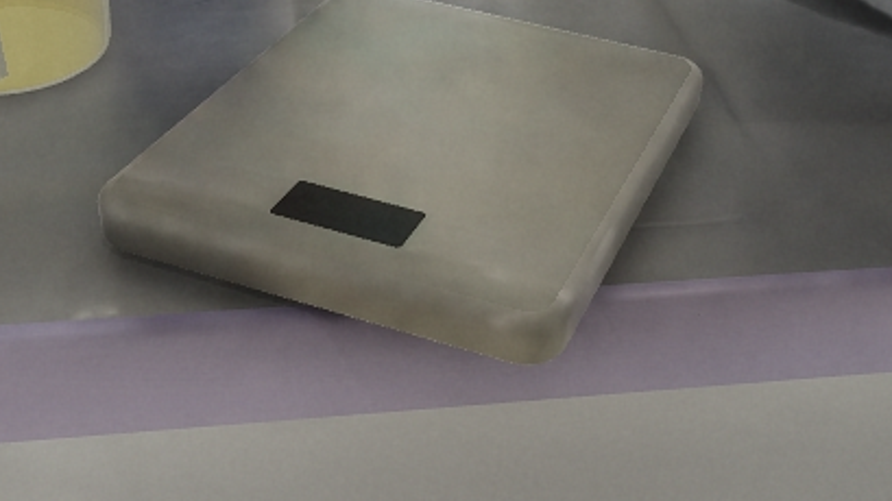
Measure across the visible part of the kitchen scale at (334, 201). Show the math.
Physical size ≈ 13.9 cm
Opposite edges: (209, 98), (634, 221)
Size in pixels = √((634 - 209)² + (221 - 98)²) = 442 px
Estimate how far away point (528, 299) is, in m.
0.327
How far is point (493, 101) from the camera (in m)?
0.404
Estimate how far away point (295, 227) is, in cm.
34.5
